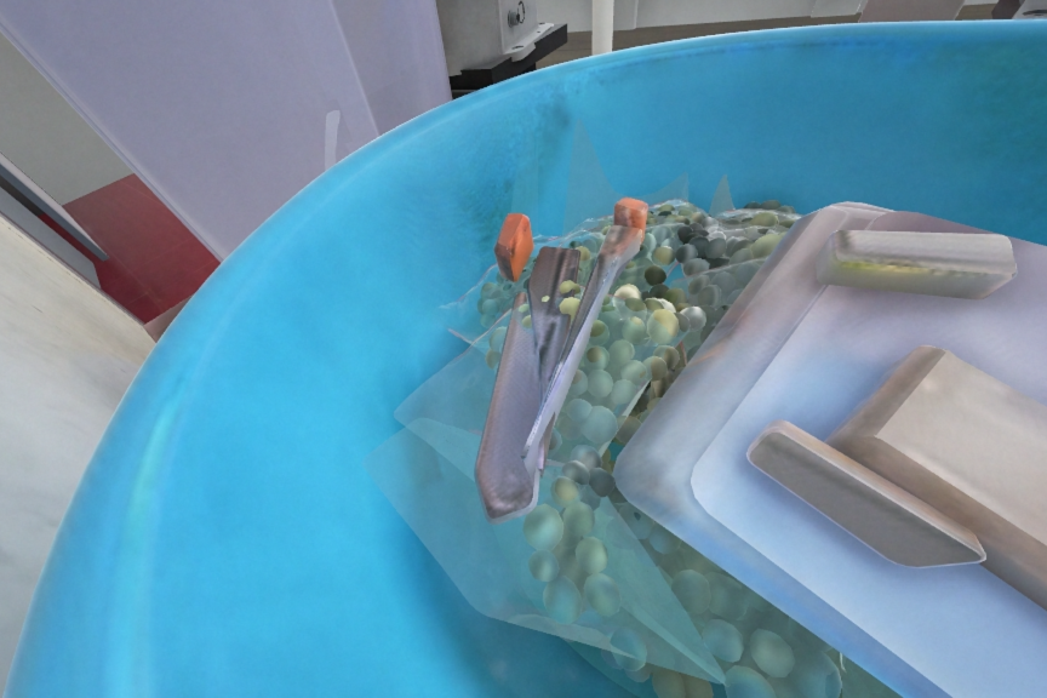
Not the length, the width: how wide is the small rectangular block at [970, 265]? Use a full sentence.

A gripper closing on the small rectangular block at [970, 265] needs an opening of about 12 mm.

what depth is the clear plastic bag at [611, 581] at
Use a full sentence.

The scene depth at the clear plastic bag at [611, 581] is 61 mm.

